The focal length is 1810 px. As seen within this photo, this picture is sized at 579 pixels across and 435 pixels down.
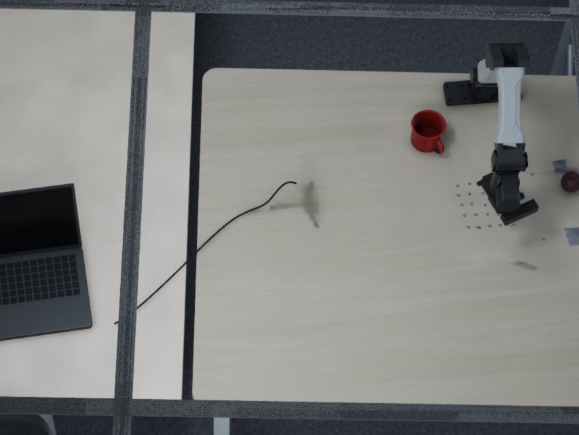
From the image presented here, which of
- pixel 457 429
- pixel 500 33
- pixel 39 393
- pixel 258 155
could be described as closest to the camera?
pixel 39 393

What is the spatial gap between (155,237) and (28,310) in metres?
0.37

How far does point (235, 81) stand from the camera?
470.6cm

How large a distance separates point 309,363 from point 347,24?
170.2 centimetres

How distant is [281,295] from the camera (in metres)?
4.40

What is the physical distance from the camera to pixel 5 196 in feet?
14.00

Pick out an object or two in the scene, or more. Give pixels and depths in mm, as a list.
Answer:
- laptop (34, 240): 4389 mm
- red mug (424, 122): 4635 mm

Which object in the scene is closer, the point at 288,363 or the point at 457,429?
the point at 288,363

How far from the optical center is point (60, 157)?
457.4cm

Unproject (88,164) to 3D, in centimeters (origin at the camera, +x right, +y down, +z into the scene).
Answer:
(-50.8, -13.3, 456.6)

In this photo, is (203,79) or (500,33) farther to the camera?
(500,33)

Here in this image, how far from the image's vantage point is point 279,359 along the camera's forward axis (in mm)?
4318

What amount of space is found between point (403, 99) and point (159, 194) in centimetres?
68.9

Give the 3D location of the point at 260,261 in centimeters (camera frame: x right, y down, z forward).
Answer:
(-7.2, 10.8, 444.7)

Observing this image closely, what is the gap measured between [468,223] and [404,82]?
0.44 metres

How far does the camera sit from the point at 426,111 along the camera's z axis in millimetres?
4591

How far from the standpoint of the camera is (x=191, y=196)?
212.09 inches

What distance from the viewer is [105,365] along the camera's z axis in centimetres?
429.4
